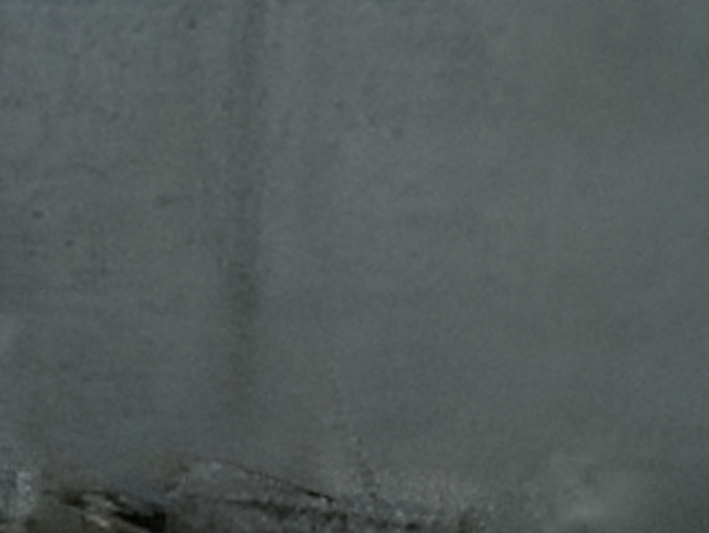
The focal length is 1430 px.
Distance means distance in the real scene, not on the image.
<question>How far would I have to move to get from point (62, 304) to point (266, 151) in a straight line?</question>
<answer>Close to 1.2 ft.</answer>
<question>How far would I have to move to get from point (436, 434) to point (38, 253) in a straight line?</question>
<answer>Close to 2.1 ft.</answer>
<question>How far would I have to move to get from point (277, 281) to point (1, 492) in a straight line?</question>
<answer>Close to 1.7 ft.</answer>
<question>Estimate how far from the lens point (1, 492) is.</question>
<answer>6.8 ft or so.</answer>
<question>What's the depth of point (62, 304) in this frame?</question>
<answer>6.7 ft, roughly.</answer>
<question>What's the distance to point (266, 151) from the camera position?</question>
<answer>About 6.7 ft from the camera.</answer>
